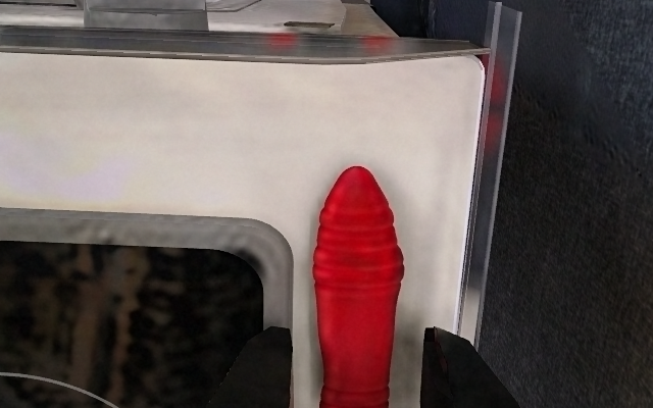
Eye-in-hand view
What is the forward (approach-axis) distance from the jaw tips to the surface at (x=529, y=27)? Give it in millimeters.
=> 359 millimeters
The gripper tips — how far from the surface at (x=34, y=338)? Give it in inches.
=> 3.6 inches
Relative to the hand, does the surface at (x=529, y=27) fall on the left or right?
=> right
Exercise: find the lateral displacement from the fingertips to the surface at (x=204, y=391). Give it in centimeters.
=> left 4.4 centimeters
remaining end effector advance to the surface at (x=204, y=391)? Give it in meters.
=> 0.010 meters
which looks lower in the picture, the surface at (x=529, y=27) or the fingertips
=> the fingertips
